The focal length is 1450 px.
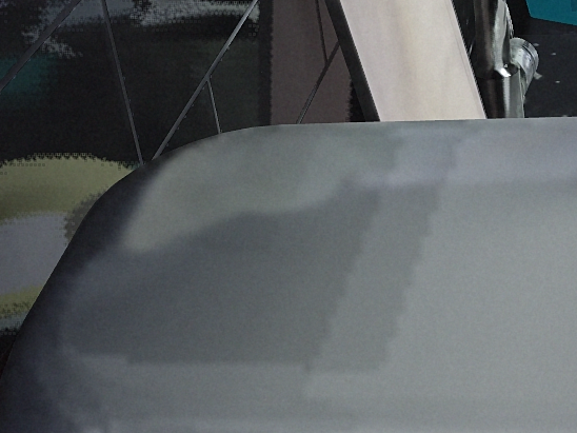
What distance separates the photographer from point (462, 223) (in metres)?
0.429

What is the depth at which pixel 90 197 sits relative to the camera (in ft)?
2.130

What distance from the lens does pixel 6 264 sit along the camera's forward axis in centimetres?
57.8

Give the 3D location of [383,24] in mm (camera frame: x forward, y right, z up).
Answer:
(1012, 66, 133)

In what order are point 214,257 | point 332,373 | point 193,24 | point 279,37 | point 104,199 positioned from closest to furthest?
1. point 332,373
2. point 214,257
3. point 104,199
4. point 193,24
5. point 279,37

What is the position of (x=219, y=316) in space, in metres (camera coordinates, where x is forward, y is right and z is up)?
(0.410, -0.019, -0.028)

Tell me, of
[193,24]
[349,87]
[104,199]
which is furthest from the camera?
[349,87]

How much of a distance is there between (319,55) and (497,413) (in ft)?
2.135

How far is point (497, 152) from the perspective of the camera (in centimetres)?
46.0

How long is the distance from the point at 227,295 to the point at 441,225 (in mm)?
67

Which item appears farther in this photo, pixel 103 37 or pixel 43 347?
pixel 103 37

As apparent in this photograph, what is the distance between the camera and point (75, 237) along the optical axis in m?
0.464

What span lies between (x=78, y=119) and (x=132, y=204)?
6.95 inches

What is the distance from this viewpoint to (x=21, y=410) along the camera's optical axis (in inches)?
15.78

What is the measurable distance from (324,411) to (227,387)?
29 millimetres

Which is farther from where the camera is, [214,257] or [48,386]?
[214,257]

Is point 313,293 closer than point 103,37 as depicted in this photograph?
Yes

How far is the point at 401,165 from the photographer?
18.20 inches

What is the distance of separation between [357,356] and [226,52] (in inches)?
17.77

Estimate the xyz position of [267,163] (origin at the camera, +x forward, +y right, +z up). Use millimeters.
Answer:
(477, -7, 17)

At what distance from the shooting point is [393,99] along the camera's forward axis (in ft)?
3.310

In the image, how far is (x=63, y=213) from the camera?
0.625 meters

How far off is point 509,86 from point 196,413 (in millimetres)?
895
